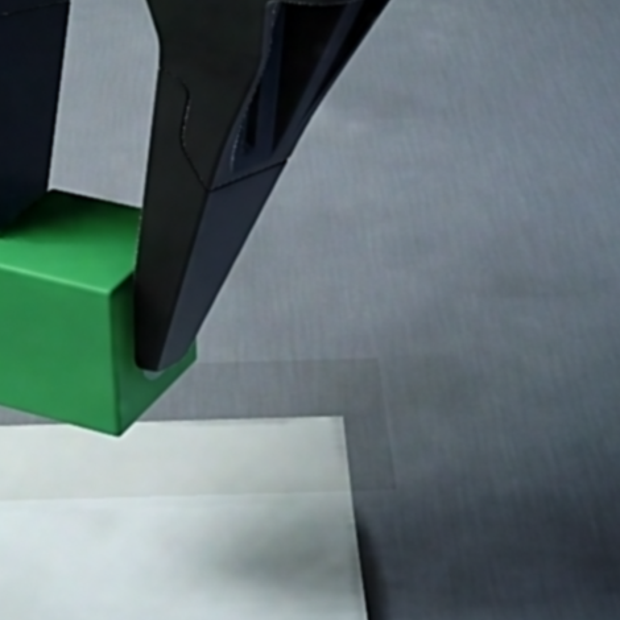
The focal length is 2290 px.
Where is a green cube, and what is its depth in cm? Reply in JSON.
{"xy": [40, 325], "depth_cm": 35.5}
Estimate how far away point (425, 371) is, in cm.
43.5
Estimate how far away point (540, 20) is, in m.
0.580
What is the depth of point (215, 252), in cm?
35.1
